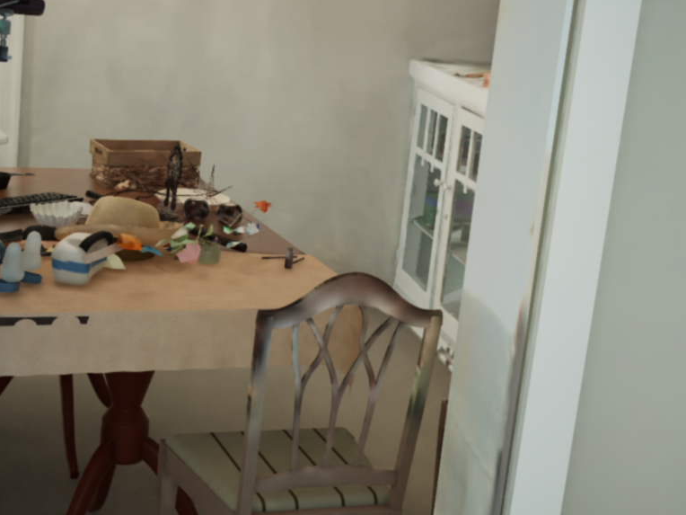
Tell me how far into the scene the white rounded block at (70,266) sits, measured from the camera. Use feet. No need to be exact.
About 10 ft
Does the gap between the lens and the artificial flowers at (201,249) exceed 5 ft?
Yes
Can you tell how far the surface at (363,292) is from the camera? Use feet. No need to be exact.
About 9 ft
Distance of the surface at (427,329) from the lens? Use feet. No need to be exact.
About 9 ft
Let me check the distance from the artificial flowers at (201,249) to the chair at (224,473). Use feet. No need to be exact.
About 2 ft
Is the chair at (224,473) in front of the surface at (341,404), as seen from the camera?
Yes
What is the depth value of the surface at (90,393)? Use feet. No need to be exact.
About 15 ft
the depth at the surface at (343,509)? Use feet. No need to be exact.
About 10 ft
